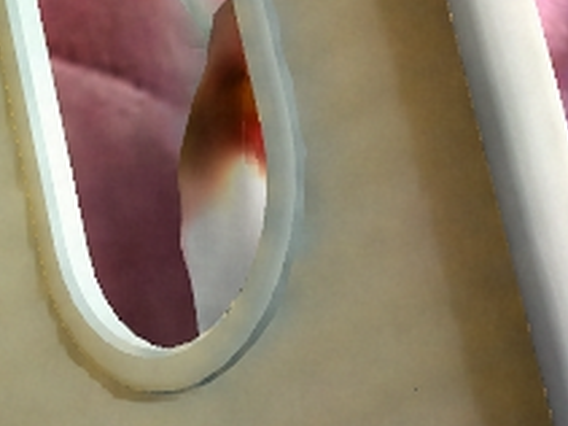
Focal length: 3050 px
I want the one farther from the camera, point (483, 416) or point (224, 295).
point (224, 295)
I want the one farther from the camera, point (518, 270) or point (12, 52).
point (12, 52)
How far into the scene is point (461, 273), counting from the camera?
about 26.0 centimeters
How much distance separates the camera from point (491, 281)?
about 25.8 centimeters
How far apart are point (461, 273) and point (224, 295) in real space, point to point?
about 4.7 centimeters
What's the range from the camera to point (561, 152)?
about 25.2 centimeters
